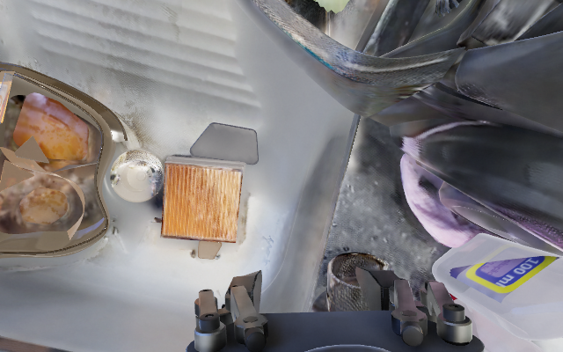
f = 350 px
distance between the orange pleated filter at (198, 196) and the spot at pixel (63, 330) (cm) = 20.7
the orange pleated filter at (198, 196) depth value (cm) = 47.9
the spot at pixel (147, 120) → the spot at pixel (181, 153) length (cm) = 7.1
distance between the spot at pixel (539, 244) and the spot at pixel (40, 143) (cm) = 56.3
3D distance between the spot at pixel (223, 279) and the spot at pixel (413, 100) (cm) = 41.8
